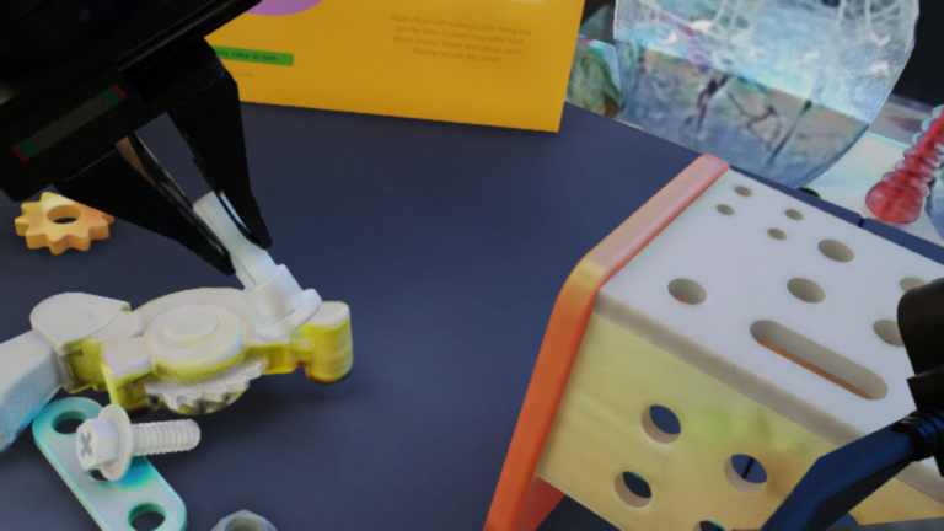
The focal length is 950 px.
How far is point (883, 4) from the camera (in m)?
1.229
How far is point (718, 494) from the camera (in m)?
0.354
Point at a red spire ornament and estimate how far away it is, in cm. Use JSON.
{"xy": [901, 196], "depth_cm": 127.5}
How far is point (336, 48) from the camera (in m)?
0.705
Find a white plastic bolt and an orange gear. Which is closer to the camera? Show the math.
White plastic bolt: pixel (105, 446), depth: about 41.9 cm
Orange gear: pixel (55, 205), depth: about 58.1 cm
Compare the depths: 41.9 < 58.1
Closer: white plastic bolt
